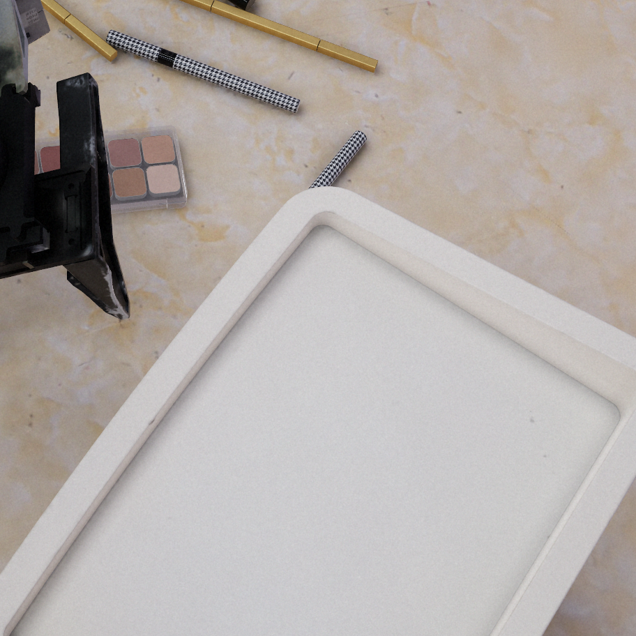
- Quick one: the houndstooth pen near (210, 76) or the surface at (461, 627), which is farther out from the camera?
a. the surface at (461, 627) b. the houndstooth pen near (210, 76)
- b
- I want the one farther from the camera, the surface at (120, 93) or the surface at (496, 327).
a. the surface at (120, 93) b. the surface at (496, 327)
- a
- between the surface at (293, 100) and the surface at (307, 281) which is further from camera
a. the surface at (307, 281) b. the surface at (293, 100)
- b
- So how far away from us is the surface at (571, 192) in this picture?
a. 539 cm b. 245 cm c. 51 cm d. 112 cm
- d
